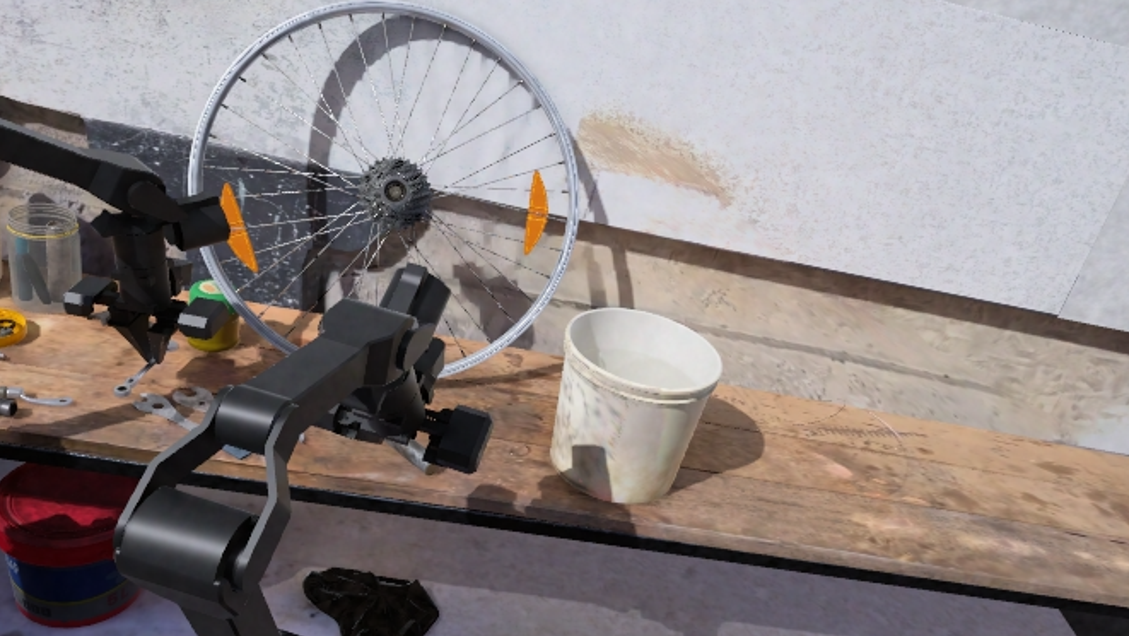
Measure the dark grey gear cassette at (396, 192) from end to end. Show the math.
True span ≈ 10.6 cm
Edges: (358, 200), (430, 186)
Span in pixels = √((430 − 358)² + (200 − 186)²) = 73 px
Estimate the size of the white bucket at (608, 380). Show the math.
True span ≈ 28.6 cm
Edges: (622, 502), (649, 313)
Span in pixels = √((649 − 622)² + (502 − 313)²) = 191 px
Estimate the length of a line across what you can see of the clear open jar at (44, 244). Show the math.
True span ≈ 16.5 cm
Edges: (44, 203), (44, 314)
Span in pixels = 314 − 203 = 111 px
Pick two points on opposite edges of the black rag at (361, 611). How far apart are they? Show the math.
True span ≈ 19.8 cm
Edges: (314, 605), (435, 621)
Span in pixels = √((435 − 314)² + (621 − 605)²) = 122 px
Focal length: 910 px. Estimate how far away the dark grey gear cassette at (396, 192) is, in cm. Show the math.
Depth = focal length × true span ÷ span in pixels = 910 × 10.6 ÷ 73 = 132.1 cm
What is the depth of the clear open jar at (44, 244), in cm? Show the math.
Depth = focal length × true span ÷ span in pixels = 910 × 16.5 ÷ 111 = 135.3 cm
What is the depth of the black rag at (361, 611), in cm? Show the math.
Depth = focal length × true span ÷ span in pixels = 910 × 19.8 ÷ 122 = 147.7 cm
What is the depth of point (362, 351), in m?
0.697
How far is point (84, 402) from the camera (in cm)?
120.0
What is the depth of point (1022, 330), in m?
1.759
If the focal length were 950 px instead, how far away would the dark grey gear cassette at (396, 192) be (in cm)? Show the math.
Depth = focal length × true span ÷ span in pixels = 950 × 10.6 ÷ 73 = 137.9 cm
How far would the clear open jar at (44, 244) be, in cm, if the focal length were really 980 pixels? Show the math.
Depth = focal length × true span ÷ span in pixels = 980 × 16.5 ÷ 111 = 145.7 cm
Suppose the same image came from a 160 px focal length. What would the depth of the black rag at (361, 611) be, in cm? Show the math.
Depth = focal length × true span ÷ span in pixels = 160 × 19.8 ÷ 122 = 26.0 cm
